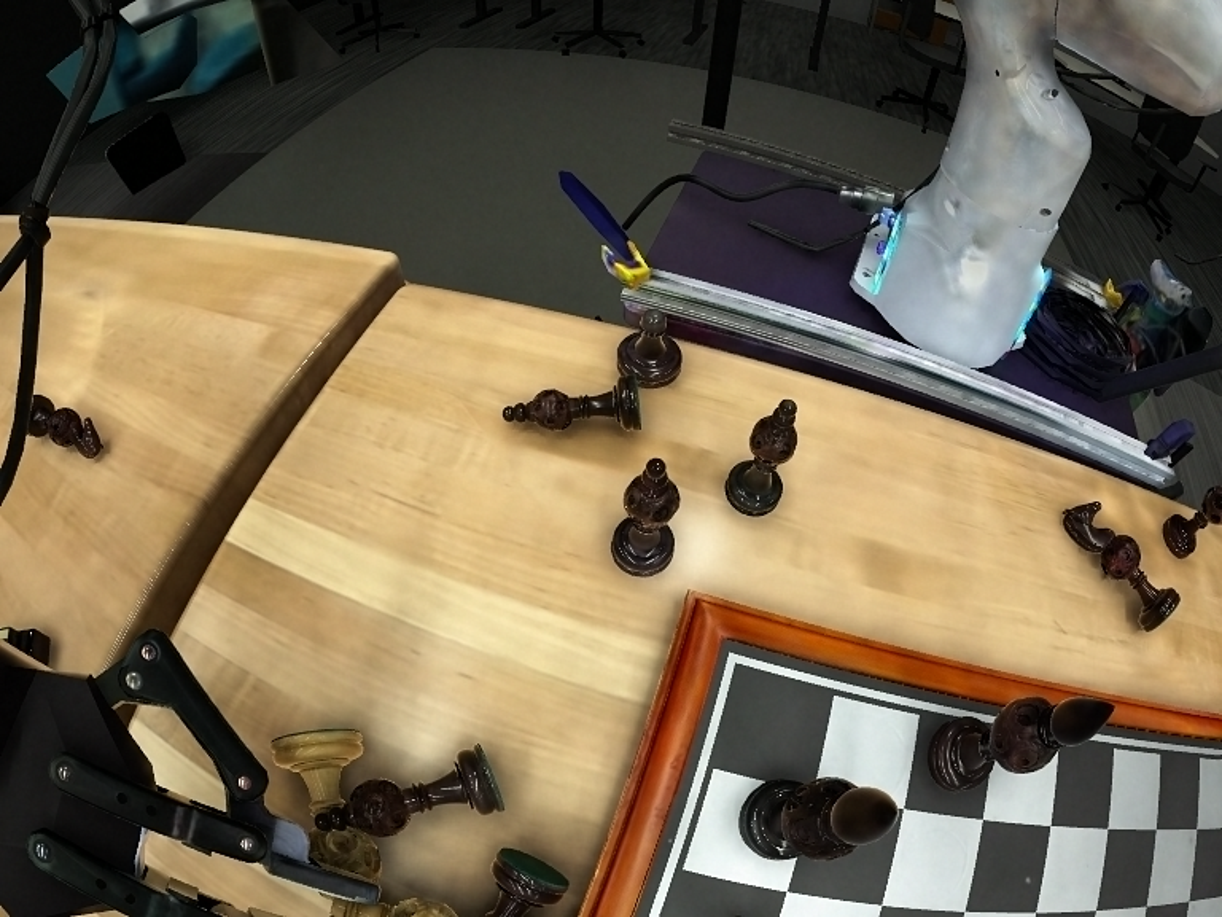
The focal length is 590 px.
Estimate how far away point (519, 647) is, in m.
0.236
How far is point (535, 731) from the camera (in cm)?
21.6
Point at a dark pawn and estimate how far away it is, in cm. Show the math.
Pixel: (654, 354)
Opposite edges: (630, 334), (679, 373)
Size in pixels = sqrt((679 - 630)^2 + (373 - 334)^2) = 63 px
Physical size ≈ 3.6 cm
Depth = focal length * physical size / size in pixels = 590 * 3.6 / 63 = 33.7 cm
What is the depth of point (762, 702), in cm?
20.5
